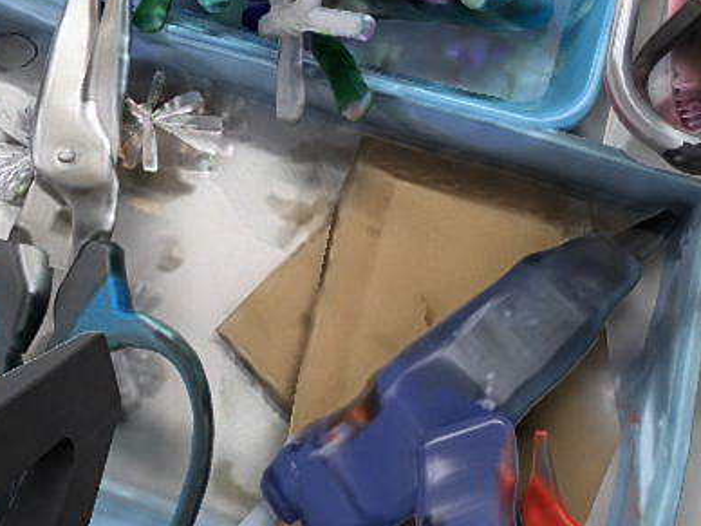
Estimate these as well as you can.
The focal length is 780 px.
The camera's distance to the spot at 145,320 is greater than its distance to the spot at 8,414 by 11 centimeters.
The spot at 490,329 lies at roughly 20 centimeters from the camera.
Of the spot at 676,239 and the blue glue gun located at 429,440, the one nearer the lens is the blue glue gun located at 429,440.
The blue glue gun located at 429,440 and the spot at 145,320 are 8 centimeters apart.
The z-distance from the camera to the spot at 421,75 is 25 centimeters.
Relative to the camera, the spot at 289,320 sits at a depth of 24 centimeters.
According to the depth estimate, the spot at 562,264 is 21 centimeters from the camera.
